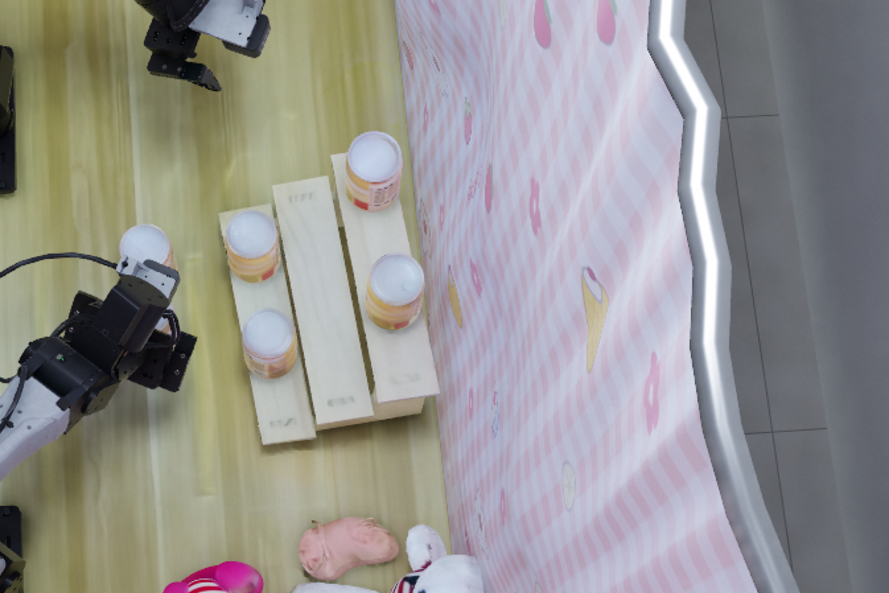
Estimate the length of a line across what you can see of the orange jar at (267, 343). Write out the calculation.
Real size: about 6.3 cm
Opposite edges: (241, 343), (295, 343)
Apparent size = 295 - 241 = 54 px
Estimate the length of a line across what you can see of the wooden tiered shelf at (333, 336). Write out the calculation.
Real size: about 30.9 cm
Opposite edges: (301, 179), (352, 425)
Apparent size = sqrt((352 - 301)^2 + (425 - 179)^2) = 251 px
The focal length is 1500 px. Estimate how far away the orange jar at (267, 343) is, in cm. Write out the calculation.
Distance = focal length * real size / apparent size = 1500 * 6.3 / 54 = 175.0 cm
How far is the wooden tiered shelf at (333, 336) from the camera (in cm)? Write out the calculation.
Distance = focal length * real size / apparent size = 1500 * 30.9 / 251 = 184.7 cm
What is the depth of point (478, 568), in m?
1.64
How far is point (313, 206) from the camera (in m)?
1.80
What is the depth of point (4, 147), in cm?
189.7
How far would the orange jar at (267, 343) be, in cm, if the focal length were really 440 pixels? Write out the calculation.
Distance = focal length * real size / apparent size = 440 * 6.3 / 54 = 51.3 cm
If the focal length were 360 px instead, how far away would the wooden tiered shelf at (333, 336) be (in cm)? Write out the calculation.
Distance = focal length * real size / apparent size = 360 * 30.9 / 251 = 44.3 cm
